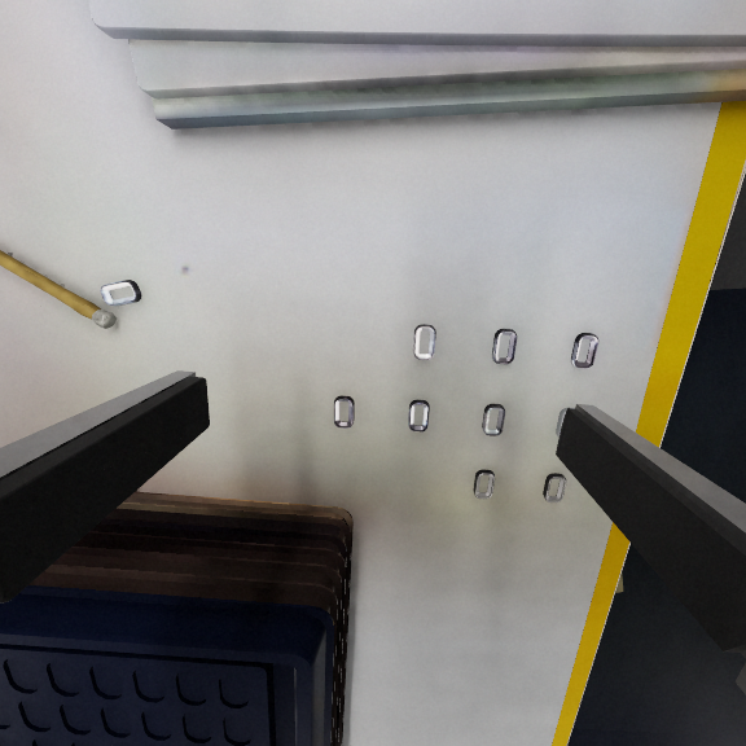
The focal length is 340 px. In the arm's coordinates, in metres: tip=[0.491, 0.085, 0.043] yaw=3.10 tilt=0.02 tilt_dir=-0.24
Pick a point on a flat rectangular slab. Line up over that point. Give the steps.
Flat rectangular slab: at (475, 84)
Spot straight below the gripper: (392, 345)
Offset right in the picture ≈ 0.020 m
Offset up in the picture ≈ 0.095 m
Picture right, in the arm's axes = (cos(yaw), sin(yaw)) = (cos(3.10), sin(3.10)) = (-0.999, 0.042)
Picture up, in the arm's axes = (-sin(yaw), cos(yaw)) = (-0.042, -0.999)
Move = offset right × picture right + offset up × picture up = 0.020 × (-0.999, 0.042) + 0.095 × (-0.042, -0.999) = (-0.024, -0.094) m
New position = tip + move = (0.491, 0.085) + (-0.024, -0.094) = (0.467, -0.009) m
Length of the move = √((-0.024)² + (-0.094)²) = 0.097 m
Lined up already (within 0.02 m)? 0.097 ≥ 0.02, so no
